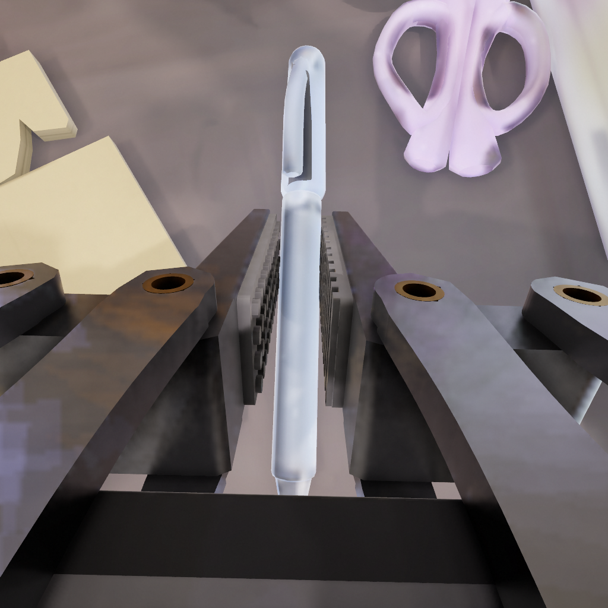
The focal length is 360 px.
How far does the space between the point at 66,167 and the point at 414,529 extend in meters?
0.173

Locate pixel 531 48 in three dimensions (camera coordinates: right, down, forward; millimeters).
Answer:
(97, -109, 154)

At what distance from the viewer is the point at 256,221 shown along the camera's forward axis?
3.51 inches

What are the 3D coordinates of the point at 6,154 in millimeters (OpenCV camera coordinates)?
(-120, -60, 145)

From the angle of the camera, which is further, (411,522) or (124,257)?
(124,257)

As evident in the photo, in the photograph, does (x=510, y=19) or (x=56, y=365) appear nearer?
(x=56, y=365)

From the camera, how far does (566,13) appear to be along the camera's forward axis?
14.7 cm

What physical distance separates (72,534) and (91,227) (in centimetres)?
14.5

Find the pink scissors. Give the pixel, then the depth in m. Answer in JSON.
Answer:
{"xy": [458, 130], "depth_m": 0.146}

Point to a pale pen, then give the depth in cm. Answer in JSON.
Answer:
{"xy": [303, 298], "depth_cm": 10.0}

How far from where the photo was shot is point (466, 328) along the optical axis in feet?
0.120

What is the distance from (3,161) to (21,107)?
0.025 meters

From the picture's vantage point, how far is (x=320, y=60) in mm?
115

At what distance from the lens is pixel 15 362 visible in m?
0.043

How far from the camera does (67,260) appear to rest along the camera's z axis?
0.453 feet

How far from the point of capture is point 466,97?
14.7 centimetres

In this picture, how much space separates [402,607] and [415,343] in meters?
0.020

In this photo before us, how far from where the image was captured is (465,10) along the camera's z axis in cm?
15.3

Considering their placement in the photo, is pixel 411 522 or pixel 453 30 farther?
pixel 453 30
